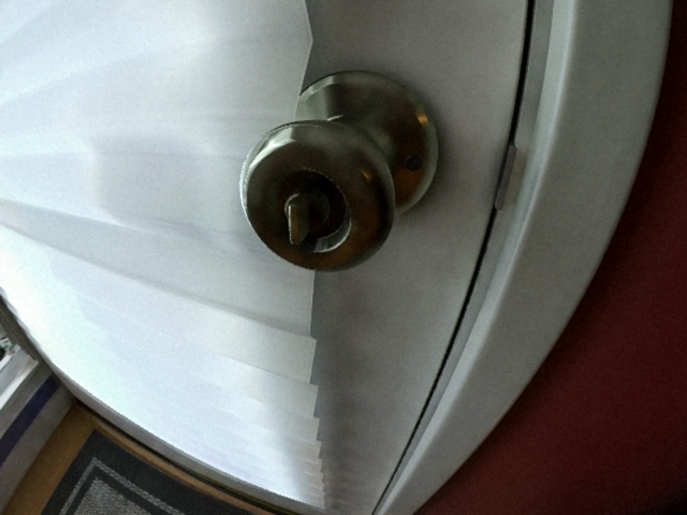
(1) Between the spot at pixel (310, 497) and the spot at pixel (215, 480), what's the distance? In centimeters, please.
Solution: 44.7 centimeters
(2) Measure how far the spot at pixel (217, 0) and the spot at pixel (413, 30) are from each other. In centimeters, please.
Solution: 7.6 centimeters
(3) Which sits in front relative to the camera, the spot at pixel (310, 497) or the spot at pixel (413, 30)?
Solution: the spot at pixel (413, 30)
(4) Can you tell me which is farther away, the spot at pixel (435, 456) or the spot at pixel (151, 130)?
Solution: the spot at pixel (435, 456)
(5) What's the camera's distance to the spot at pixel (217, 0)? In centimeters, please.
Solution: 9.9 centimeters
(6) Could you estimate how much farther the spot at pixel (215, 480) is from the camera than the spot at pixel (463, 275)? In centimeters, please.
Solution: 54.3 centimeters
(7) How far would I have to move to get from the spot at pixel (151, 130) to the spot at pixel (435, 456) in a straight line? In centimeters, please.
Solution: 29.8 centimeters
